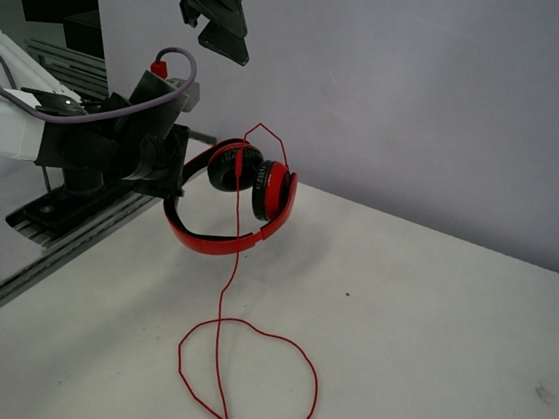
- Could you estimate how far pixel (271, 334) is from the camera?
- About 672 mm
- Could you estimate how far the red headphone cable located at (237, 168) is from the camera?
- About 725 mm
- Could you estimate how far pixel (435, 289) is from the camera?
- About 777 mm
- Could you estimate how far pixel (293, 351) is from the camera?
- About 656 mm
